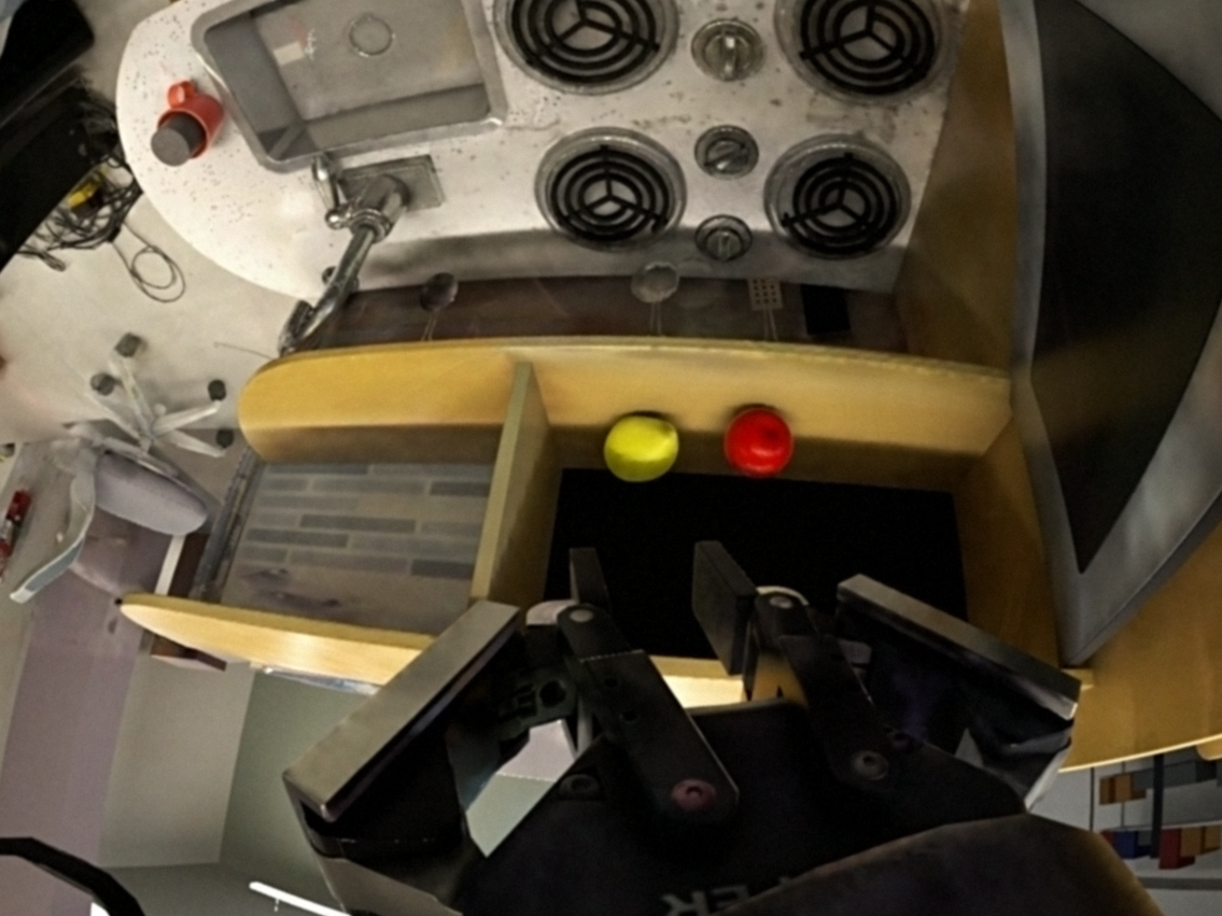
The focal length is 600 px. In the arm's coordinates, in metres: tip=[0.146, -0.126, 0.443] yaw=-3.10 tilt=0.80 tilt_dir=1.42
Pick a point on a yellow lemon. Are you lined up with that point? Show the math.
Yellow lemon: at (632, 438)
Where the gripper would land if it went straight down: (662, 41)
Offset right in the image ≈ 0.006 m, ignoring height (the point only appears left of the landing spot because of the viewpoint)
Offset up in the image ≈ -0.149 m
Image right, in the arm's axes = (cos(yaw), sin(yaw)) = (cos(-3.10), sin(-3.10)) = (-0.999, -0.042)
Image up, in the arm's axes = (-sin(yaw), cos(yaw)) = (0.042, -0.999)
Move = offset right · image right + offset up · image up = 0.006 · (-0.999, -0.042) + (-0.149) · (0.042, -0.999) = (-0.012, 0.149) m
New position = tip + move = (0.146, -0.126) + (-0.012, 0.149) = (0.134, 0.023) m
Length of the move = √((-0.012)² + 0.149²) = 0.149 m
Lined up (within 0.02 m)? 0.149 ≥ 0.02, so no
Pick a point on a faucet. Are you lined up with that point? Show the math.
Faucet: at (311, 324)
Where the gripper would land if it went straight down: (662, 41)
Offset right in the image ≈ -0.239 m
Offset up in the image ≈ -0.163 m
Image right, in the arm's axes = (cos(yaw), sin(yaw)) = (cos(-3.10), sin(-3.10)) = (-0.999, -0.042)
Image up, in the arm's axes = (-sin(yaw), cos(yaw)) = (0.042, -0.999)
Move = offset right · image right + offset up · image up = -0.239 · (-0.999, -0.042) + (-0.163) · (0.042, -0.999) = (0.232, 0.173) m
New position = tip + move = (0.146, -0.126) + (0.232, 0.173) = (0.378, 0.047) m
Length of the move = √(0.232² + 0.173²) = 0.289 m
Lined up (within 0.02 m)? 0.289 ≥ 0.02, so no
